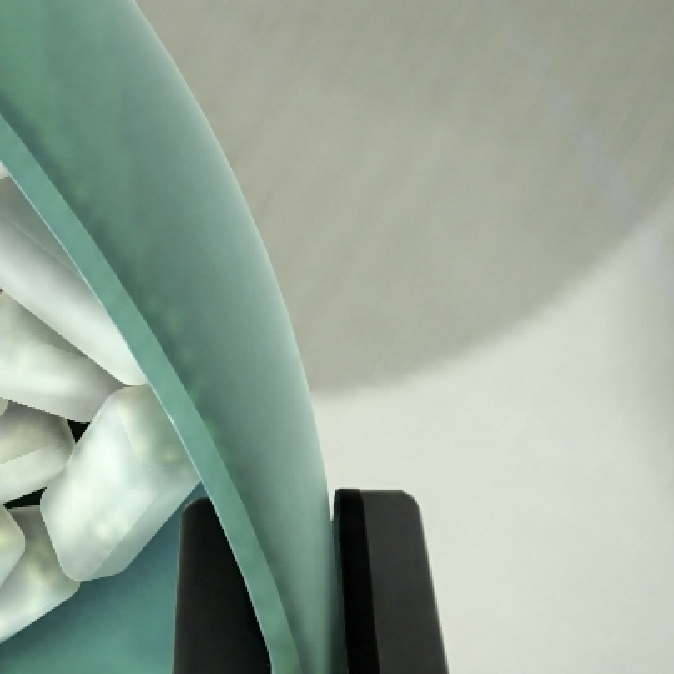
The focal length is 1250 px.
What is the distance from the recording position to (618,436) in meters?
0.218

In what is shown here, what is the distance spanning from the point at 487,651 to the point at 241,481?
7.69 inches

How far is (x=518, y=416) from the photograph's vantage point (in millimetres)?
219

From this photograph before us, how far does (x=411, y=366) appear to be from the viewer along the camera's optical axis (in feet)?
0.712

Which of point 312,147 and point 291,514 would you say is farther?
point 312,147

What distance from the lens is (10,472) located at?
13.6 centimetres

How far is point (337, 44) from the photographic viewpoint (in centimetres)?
18.9

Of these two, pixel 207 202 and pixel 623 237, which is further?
pixel 623 237

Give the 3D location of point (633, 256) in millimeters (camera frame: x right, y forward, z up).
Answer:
(46, 199, 13)

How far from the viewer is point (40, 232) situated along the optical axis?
115 millimetres

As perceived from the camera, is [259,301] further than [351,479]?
No

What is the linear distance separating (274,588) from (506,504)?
16.5 centimetres

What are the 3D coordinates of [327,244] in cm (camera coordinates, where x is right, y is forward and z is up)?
(-0.2, 20.7, 1.5)

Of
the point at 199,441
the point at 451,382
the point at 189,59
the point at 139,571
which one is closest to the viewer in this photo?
the point at 199,441

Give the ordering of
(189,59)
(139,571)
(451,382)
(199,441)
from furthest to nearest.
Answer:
(451,382) > (189,59) > (139,571) > (199,441)

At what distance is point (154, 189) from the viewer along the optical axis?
67 mm

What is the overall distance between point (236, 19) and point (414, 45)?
2.7cm

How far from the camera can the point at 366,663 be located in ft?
0.262

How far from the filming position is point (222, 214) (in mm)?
79

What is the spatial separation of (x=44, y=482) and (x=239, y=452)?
83 millimetres

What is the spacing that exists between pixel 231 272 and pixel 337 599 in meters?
0.029

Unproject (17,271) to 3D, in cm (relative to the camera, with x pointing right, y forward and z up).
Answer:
(-3.0, 11.7, 0.6)
